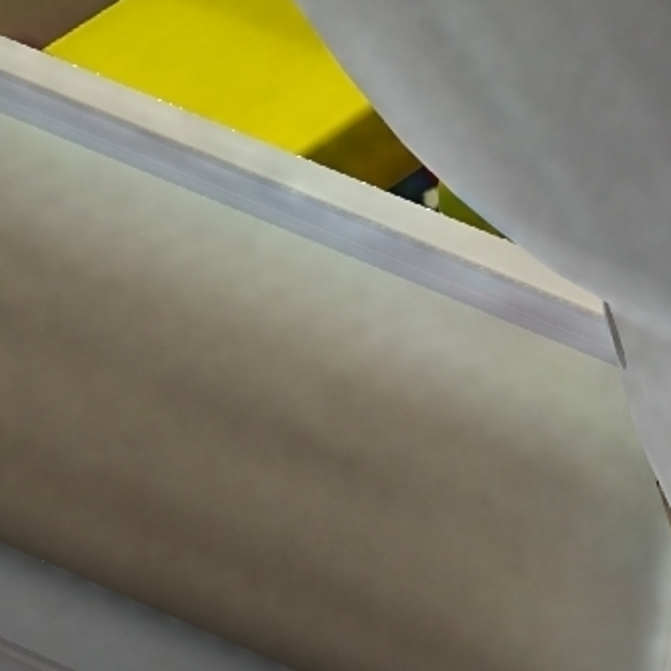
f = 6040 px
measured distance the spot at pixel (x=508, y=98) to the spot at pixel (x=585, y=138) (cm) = 0.3
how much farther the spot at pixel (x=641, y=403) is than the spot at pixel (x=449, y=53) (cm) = 5.1
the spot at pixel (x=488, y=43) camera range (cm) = 23.3
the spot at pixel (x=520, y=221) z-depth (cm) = 24.9
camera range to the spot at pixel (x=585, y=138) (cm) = 23.5
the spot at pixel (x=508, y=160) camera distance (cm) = 24.2
